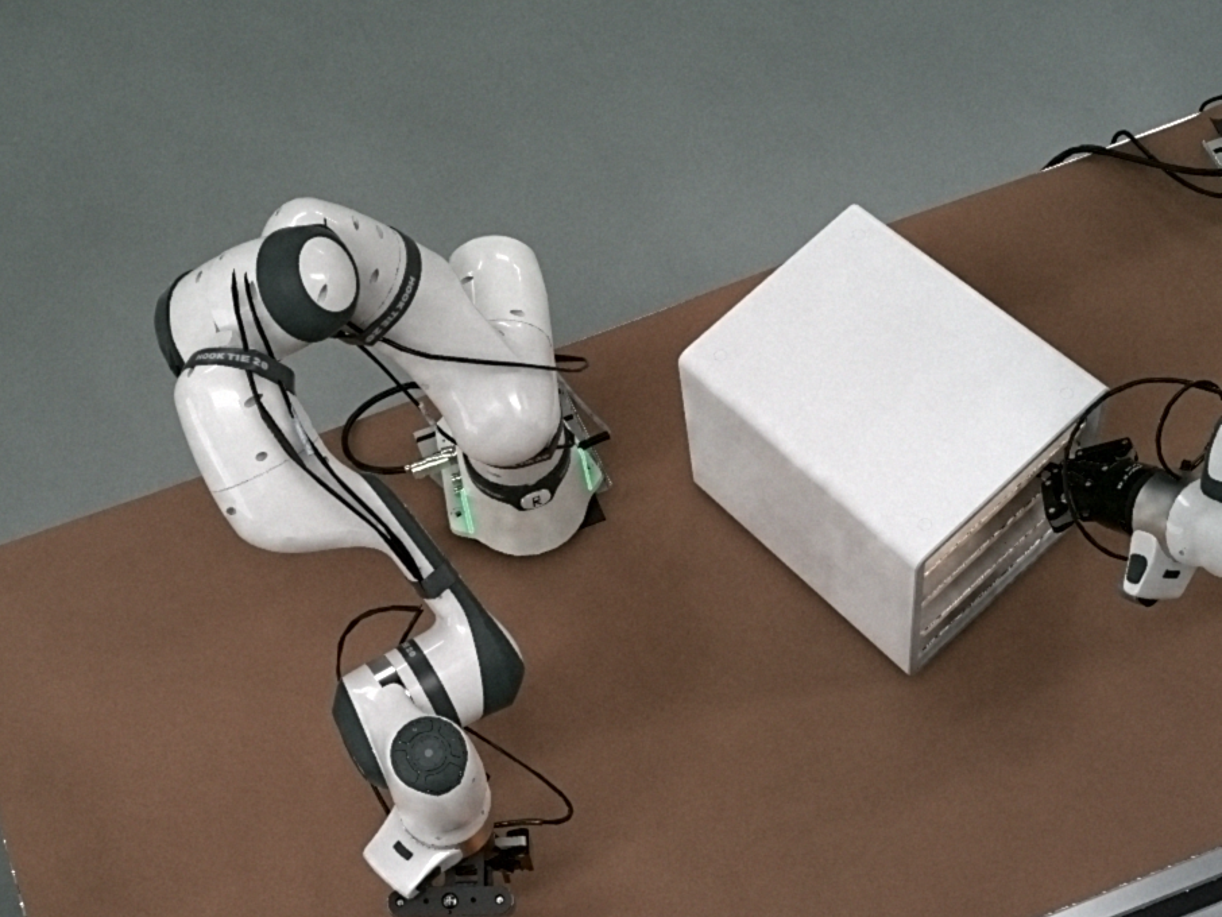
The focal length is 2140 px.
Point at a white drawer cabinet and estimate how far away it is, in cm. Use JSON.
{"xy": [881, 480], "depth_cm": 216.3}
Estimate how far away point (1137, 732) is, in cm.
231.5
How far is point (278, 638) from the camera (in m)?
2.48
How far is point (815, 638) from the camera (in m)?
2.41
